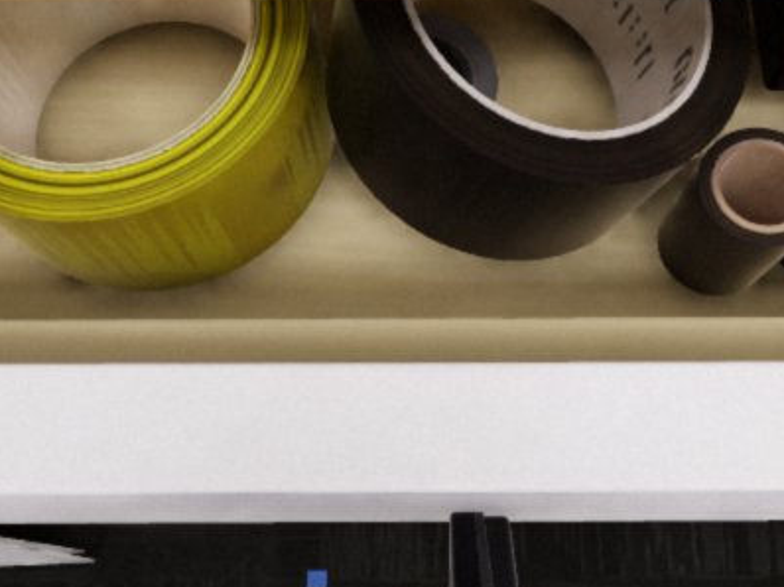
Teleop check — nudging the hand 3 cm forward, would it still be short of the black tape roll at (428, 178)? Yep
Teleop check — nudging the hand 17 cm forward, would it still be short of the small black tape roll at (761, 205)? Nope
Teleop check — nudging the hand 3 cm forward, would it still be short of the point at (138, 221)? Yep
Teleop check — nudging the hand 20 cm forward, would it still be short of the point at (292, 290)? Nope
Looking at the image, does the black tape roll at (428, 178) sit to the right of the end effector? Nope
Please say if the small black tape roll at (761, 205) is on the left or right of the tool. Right!
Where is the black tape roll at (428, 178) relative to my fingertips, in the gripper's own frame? 1.1 cm left / 7.2 cm up / 4.7 cm forward
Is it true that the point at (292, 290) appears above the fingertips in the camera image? Yep
